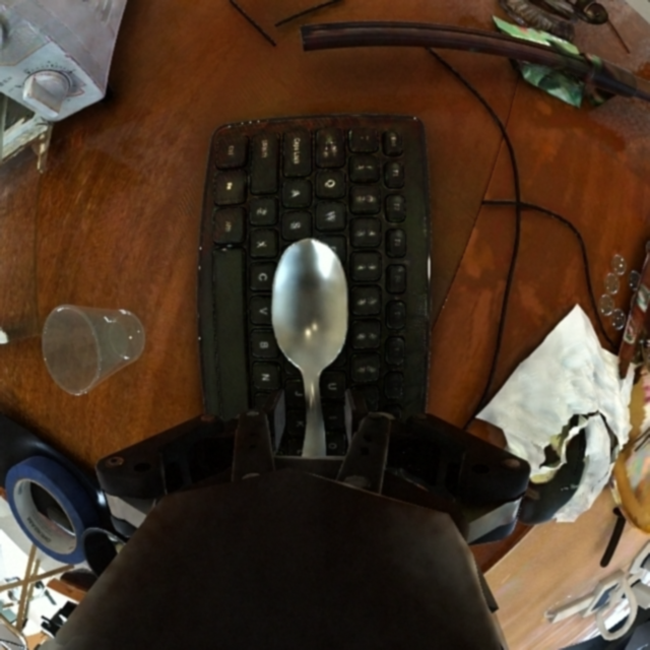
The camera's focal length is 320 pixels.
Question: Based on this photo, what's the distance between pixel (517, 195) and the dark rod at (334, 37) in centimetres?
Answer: 15.6 centimetres

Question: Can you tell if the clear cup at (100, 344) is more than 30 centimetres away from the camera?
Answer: No

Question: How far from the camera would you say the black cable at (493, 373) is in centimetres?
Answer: 19.8 centimetres

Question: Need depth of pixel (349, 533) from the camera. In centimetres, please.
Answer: 3.2 centimetres

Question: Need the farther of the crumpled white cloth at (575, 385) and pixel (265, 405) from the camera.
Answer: The crumpled white cloth at (575, 385)

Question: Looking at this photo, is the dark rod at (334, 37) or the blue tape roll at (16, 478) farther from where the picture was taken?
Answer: The blue tape roll

